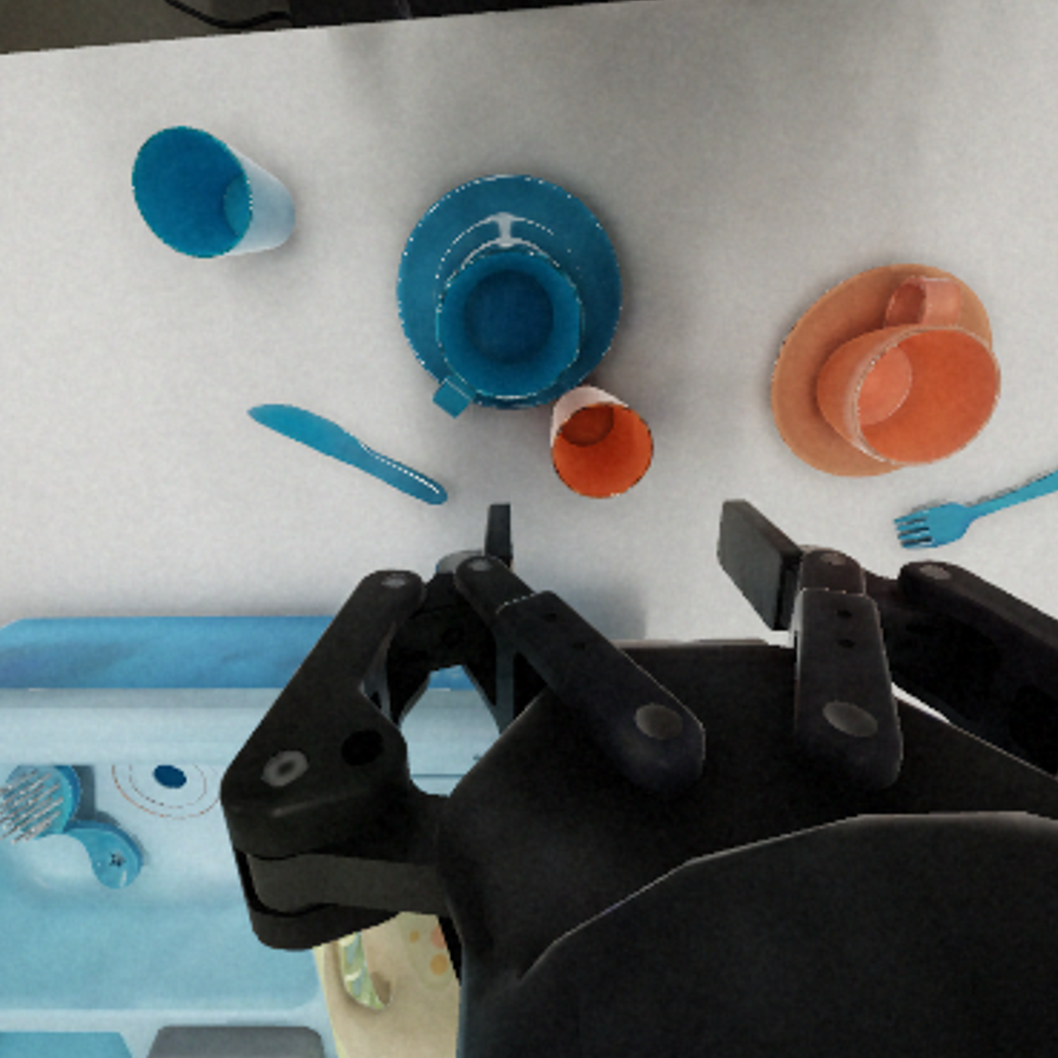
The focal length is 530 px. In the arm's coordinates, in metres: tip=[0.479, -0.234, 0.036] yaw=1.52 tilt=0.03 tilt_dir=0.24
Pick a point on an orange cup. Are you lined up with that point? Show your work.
Orange cup: pixel (597, 448)
Where the gripper would land: (576, 432)
Offset right in the image: about 0.010 m
Offset up in the image: about -0.006 m
Image right, in the arm's axes = (cos(yaw), sin(yaw)) = (cos(1.52), sin(1.52)) = (0.051, 0.999)
Image up, in the arm's axes = (-sin(yaw), cos(yaw)) = (-0.999, 0.051)
Move = offset right * image right + offset up * image up = 0.010 * (0.051, 0.999) + (-0.006) * (-0.999, 0.051) = (0.007, 0.010) m
Goal = tip + move = (0.479, -0.234) + (0.007, 0.010) = (0.486, -0.224) m
Length of the move = sqrt(0.007^2 + 0.010^2) = 0.012 m
Lined up (within 0.02 m)? 0.012 < 0.02, so yes
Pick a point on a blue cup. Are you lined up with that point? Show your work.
Blue cup: pixel (508, 302)
Where the gripper would land: (576, 432)
Offset right in the image: about -0.031 m
Offset up in the image: about 0.063 m
Image right, in the arm's axes = (cos(yaw), sin(yaw)) = (cos(1.52), sin(1.52)) = (0.051, 0.999)
Image up, in the arm's axes = (-sin(yaw), cos(yaw)) = (-0.999, 0.051)
Move = offset right * image right + offset up * image up = -0.031 * (0.051, 0.999) + 0.063 * (-0.999, 0.051) = (-0.065, -0.028) m
Goal = tip + move = (0.479, -0.234) + (-0.065, -0.028) = (0.414, -0.262) m
Length of the move = sqrt((-0.065)^2 + (-0.028)^2) = 0.071 m
Lined up (within 0.02 m)? 0.071 >= 0.02, so no
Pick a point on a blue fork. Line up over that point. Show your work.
Blue fork: pixel (941, 520)
Where the gripper would land: (576, 432)
Offset right in the image: about 0.187 m
Offset up in the image: about -0.050 m
Image right, in the arm's axes = (cos(yaw), sin(yaw)) = (cos(1.52), sin(1.52)) = (0.051, 0.999)
Image up, in the arm's axes = (-sin(yaw), cos(yaw)) = (-0.999, 0.051)
Move = offset right * image right + offset up * image up = 0.187 * (0.051, 0.999) + (-0.050) * (-0.999, 0.051) = (0.059, 0.184) m
Goal = tip + move = (0.479, -0.234) + (0.059, 0.184) = (0.538, -0.050) m
Length of the move = sqrt(0.059^2 + 0.184^2) = 0.193 m
Already lined up (within 0.02 m)? 0.193 >= 0.02, so no
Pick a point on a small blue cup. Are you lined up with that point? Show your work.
Small blue cup: pixel (184, 182)
Where the gripper would land: (576, 432)
Offset right in the image: about -0.154 m
Offset up in the image: about 0.112 m
Image right, in the arm's axes = (cos(yaw), sin(yaw)) = (cos(1.52), sin(1.52)) = (0.051, 0.999)
Image up, in the arm's axes = (-sin(yaw), cos(yaw)) = (-0.999, 0.051)
Move = offset right * image right + offset up * image up = -0.154 * (0.051, 0.999) + 0.112 * (-0.999, 0.051) = (-0.120, -0.148) m
Goal = tip + move = (0.479, -0.234) + (-0.120, -0.148) = (0.359, -0.382) m
Length of the move = sqrt((-0.120)^2 + (-0.148)^2) = 0.191 m
Lined up (within 0.02 m)? 0.191 >= 0.02, so no
